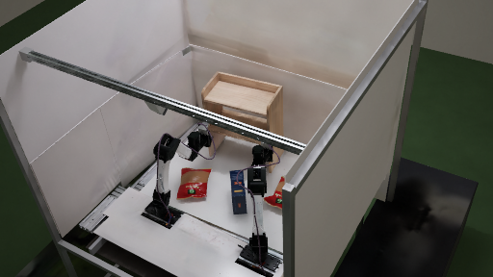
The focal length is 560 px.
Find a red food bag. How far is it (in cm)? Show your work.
Location: (190, 185)
Opposite edges: (181, 181), (206, 185)
Span in pixels = √((206 − 181)² + (185 − 181)²) = 25 px
Real span ≈ 14.9 cm
Depth = focal length × real span / span in pixels = 560 × 14.9 / 25 = 333.8 cm
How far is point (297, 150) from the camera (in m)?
1.83
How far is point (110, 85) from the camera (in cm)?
215.3
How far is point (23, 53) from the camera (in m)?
2.32
